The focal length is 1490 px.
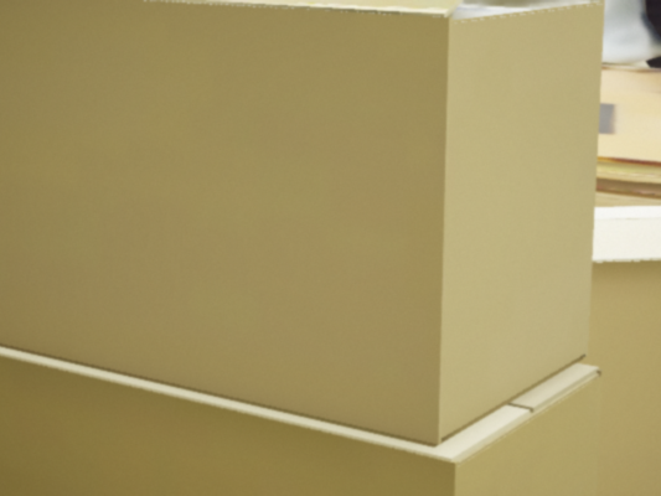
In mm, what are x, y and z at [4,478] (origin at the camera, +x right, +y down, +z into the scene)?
(-270, 190, 1237)

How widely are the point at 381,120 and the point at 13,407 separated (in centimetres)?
42.9

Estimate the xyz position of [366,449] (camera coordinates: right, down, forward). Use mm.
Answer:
(25, 138, 1026)

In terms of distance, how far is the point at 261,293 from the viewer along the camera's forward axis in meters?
1.066

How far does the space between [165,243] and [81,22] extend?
0.176m

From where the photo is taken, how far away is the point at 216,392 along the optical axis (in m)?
1.107

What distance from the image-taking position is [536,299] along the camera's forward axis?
3.633 ft

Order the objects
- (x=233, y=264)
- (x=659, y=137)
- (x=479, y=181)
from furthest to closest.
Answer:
(x=659, y=137) > (x=233, y=264) > (x=479, y=181)

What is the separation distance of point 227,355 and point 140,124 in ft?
0.594

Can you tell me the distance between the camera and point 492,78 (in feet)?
3.288

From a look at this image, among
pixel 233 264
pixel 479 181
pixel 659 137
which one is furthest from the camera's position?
pixel 659 137

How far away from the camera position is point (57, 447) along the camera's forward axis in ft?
3.920

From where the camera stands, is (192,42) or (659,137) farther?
(659,137)

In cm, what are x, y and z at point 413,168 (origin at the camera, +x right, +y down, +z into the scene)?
(5.4, -5.2, 97.6)

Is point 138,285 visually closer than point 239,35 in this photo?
No

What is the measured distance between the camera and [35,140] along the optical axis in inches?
45.73

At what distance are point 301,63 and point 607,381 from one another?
64.4 centimetres

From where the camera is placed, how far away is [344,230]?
101.6cm

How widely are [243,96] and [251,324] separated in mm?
165

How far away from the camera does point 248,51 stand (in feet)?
3.387

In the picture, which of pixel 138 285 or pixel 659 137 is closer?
pixel 138 285

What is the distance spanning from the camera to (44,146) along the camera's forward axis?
3.798 ft

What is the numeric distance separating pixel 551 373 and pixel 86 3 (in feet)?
1.482
